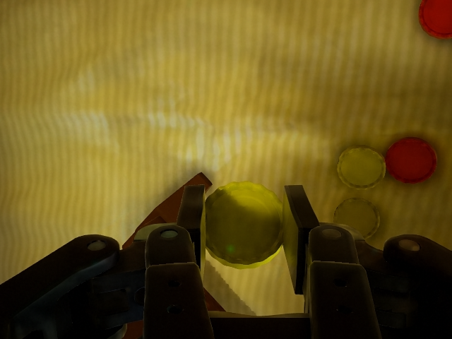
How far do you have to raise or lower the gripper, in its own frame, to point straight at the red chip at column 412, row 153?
21 millimetres down
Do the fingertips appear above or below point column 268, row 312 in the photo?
above
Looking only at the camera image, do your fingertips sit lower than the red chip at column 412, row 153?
yes
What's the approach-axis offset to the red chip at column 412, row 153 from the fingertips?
140 millimetres
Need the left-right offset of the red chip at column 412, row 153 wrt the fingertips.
116 millimetres right
